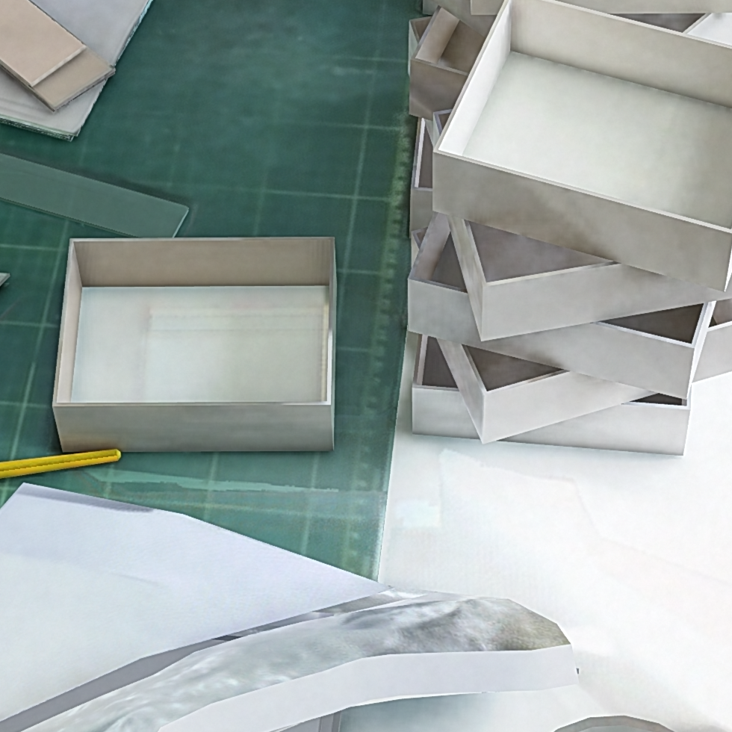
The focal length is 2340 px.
distance camera the open box @ column 225, row 374
In inches, please. -> 46.4 inches
Depth of point column 129, row 700 from the viewer, in inches? -> 37.8 inches
Estimate the distance between the camera and the yellow paintbrush @ column 87, row 459. In inches, please. -> 45.1 inches
What's farther from the viewpoint: point column 221, row 438 or point column 582, row 190? -> point column 221, row 438
Give the depth of the ruler @ column 132, row 205 relative to the camera. In inches, please. -> 49.0 inches
